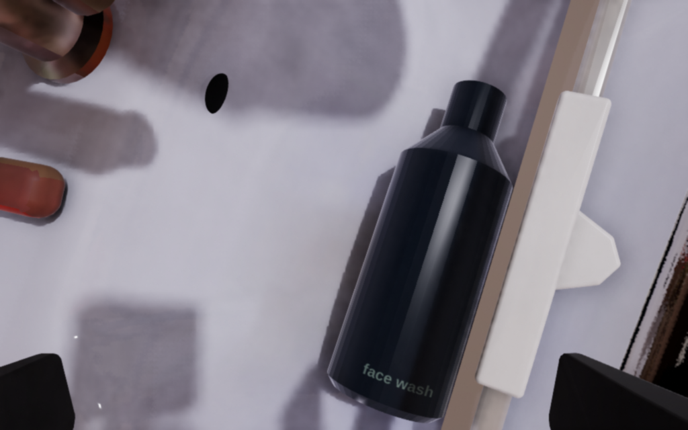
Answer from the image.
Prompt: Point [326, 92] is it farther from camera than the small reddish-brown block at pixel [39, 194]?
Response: yes

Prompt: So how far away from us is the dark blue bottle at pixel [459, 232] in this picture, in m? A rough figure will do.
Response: approx. 0.21 metres

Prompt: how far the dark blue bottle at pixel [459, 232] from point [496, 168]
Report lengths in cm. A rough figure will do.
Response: approx. 4 centimetres

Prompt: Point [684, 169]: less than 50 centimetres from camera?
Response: yes

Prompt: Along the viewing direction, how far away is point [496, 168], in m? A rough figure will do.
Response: approx. 0.22 metres

